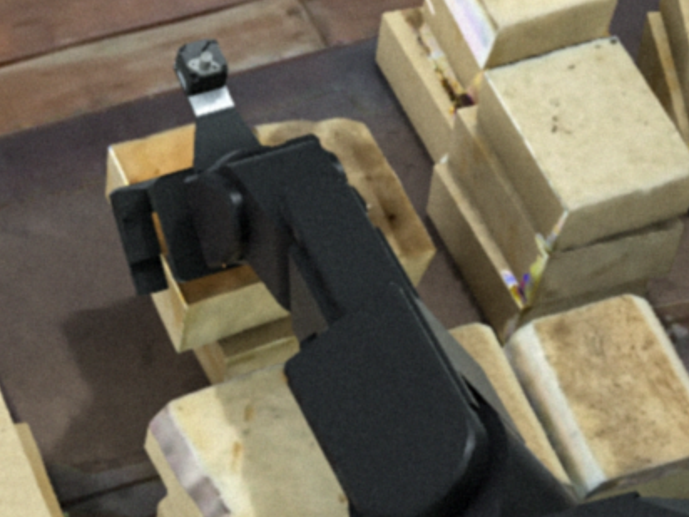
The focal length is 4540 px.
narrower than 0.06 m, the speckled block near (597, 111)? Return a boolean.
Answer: False
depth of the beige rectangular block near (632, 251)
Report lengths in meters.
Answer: 2.96 m.
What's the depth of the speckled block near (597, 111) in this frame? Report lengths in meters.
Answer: 2.95 m.
